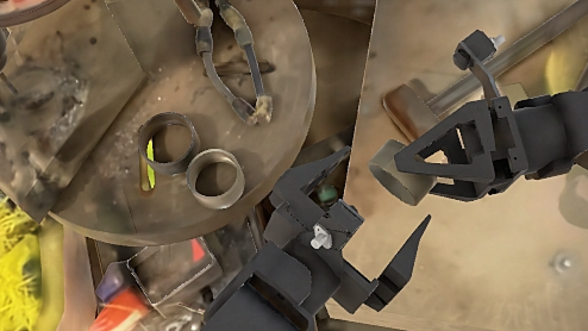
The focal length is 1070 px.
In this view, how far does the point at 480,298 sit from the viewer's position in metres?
1.31

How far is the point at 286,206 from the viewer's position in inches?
34.46

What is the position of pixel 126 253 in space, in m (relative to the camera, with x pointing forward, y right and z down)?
(1.652, -0.258, 0.135)

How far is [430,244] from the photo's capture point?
134.4cm

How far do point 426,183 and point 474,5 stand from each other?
60.3 cm

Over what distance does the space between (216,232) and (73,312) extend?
26.8 cm

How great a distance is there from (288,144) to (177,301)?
528 mm

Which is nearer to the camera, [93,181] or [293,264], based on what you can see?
[293,264]

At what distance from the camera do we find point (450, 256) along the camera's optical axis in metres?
1.34

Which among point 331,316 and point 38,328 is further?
point 38,328

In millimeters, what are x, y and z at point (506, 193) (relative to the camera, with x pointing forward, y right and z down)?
(1357, 264, 35)

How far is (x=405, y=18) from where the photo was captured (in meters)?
1.47

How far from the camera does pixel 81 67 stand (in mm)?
1119

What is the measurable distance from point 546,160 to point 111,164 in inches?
18.16

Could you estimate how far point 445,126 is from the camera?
35.61 inches

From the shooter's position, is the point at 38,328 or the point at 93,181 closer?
the point at 93,181

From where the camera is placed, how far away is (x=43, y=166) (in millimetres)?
1082
